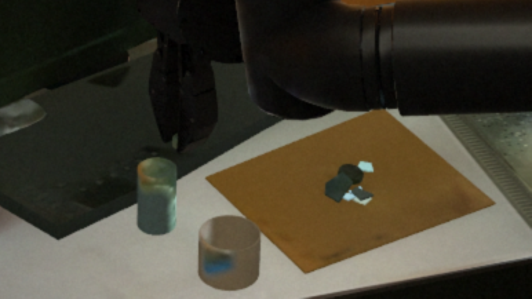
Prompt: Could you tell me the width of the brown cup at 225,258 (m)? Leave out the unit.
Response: 0.06

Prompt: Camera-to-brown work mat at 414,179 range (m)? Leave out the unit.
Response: 2.02

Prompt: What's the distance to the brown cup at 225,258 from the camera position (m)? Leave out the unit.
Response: 1.84

